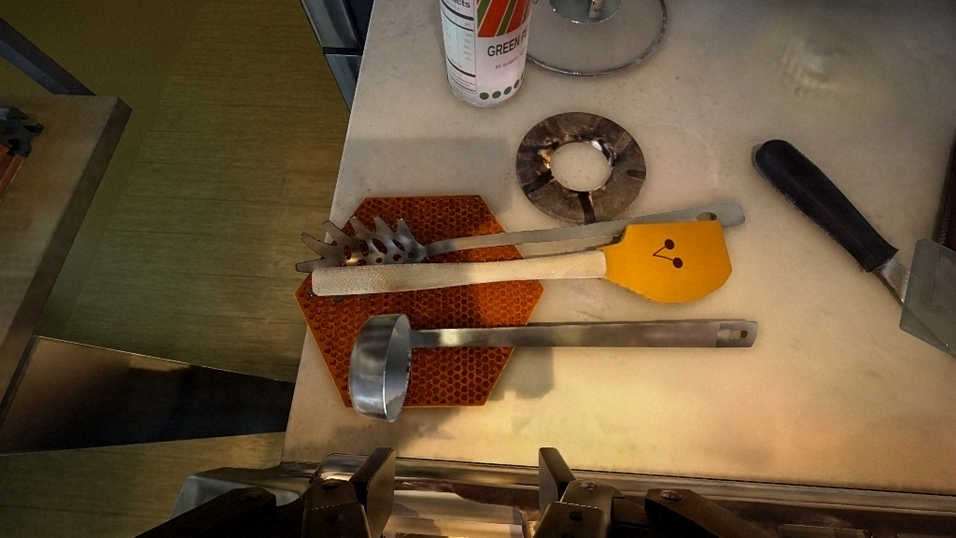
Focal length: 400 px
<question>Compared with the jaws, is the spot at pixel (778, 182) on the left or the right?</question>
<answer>Right.</answer>
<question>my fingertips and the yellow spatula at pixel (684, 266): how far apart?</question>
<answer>9.5 inches.</answer>
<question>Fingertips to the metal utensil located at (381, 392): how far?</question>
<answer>3.5 inches.</answer>
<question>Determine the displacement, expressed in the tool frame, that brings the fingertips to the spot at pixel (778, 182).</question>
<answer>Right: 10.1 inches / up: 6.9 inches / forward: 6.3 inches.</answer>
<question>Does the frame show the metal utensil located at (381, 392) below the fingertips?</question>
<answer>No.</answer>
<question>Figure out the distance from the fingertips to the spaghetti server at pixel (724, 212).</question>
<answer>11.8 inches.</answer>
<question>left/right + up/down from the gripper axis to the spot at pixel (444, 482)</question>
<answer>Left: 0.6 inches / down: 1.5 inches.</answer>
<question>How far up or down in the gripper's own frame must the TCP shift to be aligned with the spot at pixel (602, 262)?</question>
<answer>Up: 4.0 inches.</answer>
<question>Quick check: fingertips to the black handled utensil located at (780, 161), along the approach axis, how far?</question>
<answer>6.0 inches.</answer>
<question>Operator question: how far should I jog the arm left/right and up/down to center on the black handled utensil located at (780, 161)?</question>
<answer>Right: 10.0 inches / up: 7.5 inches.</answer>
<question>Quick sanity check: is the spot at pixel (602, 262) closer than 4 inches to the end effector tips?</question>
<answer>No.</answer>
